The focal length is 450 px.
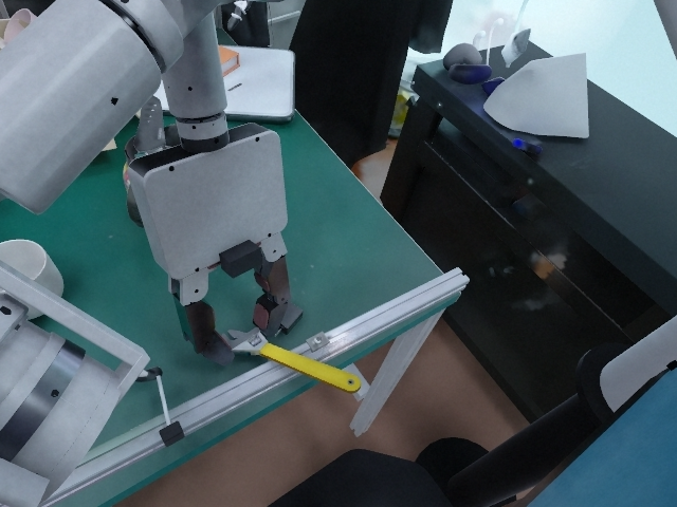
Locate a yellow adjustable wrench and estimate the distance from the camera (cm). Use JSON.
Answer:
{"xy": [251, 346], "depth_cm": 59.9}

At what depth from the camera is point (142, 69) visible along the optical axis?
276mm

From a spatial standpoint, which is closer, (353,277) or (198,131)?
(198,131)

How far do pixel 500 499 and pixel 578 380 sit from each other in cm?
51.6

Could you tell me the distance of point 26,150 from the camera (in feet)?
0.78

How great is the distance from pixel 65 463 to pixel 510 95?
114.2 cm

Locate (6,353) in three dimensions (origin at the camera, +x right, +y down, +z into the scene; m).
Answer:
(-0.178, 0.054, 0.237)

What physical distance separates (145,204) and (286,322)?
0.30 metres

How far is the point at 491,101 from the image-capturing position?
109.3 cm

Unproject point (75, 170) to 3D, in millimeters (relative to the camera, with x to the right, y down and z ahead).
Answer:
(-161, -51, 271)

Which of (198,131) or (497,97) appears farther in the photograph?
(497,97)

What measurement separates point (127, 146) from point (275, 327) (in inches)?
14.25

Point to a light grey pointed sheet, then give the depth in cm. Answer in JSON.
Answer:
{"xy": [544, 98], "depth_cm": 111.4}

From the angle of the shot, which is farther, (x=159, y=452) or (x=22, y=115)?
(x=159, y=452)

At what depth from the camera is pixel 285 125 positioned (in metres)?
0.97

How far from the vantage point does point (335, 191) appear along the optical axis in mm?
877

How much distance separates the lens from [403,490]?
101.0 cm

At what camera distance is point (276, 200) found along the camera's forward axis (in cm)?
51.8

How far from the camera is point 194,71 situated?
383mm
